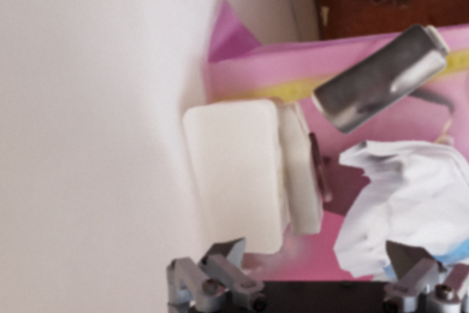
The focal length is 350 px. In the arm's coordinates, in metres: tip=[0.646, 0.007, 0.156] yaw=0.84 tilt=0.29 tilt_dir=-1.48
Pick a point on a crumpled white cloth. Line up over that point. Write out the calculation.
Crumpled white cloth: pixel (423, 173)
Going straight down, the gripper lands at: (338, 172)
Error right in the picture ≈ 0.073 m
Error up in the picture ≈ 0.028 m
Picture right, in the arm's axes = (cos(yaw), sin(yaw)) = (cos(0.84), sin(0.84)) = (0.667, 0.745)
Picture up, in the arm's axes = (-sin(yaw), cos(yaw)) = (-0.745, 0.667)
Move = error right * picture right + error up * picture up = 0.073 * (0.667, 0.745) + 0.028 * (-0.745, 0.667) = (0.028, 0.073) m
Goal = tip + move = (0.646, 0.007) + (0.028, 0.073) = (0.674, 0.080) m
Distance to move = sqrt(0.028^2 + 0.073^2) = 0.078 m
Lined up to begin with (within 0.02 m)? 0.078 >= 0.02, so no
